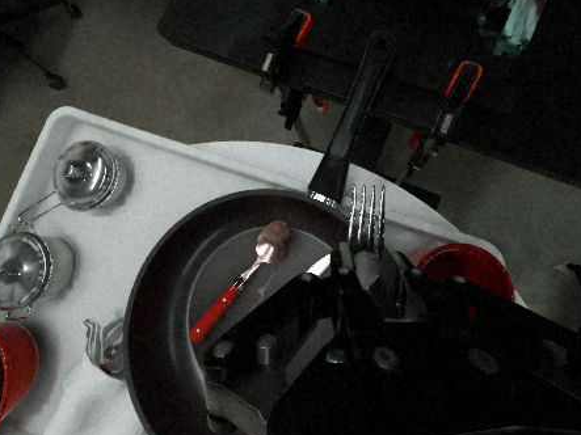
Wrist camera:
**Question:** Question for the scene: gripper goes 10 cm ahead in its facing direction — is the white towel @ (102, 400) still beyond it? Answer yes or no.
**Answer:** no

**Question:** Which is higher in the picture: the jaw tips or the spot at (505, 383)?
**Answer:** the jaw tips

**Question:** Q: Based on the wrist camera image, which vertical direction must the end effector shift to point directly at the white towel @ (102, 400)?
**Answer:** down

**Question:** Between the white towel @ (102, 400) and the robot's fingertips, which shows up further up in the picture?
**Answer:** the robot's fingertips

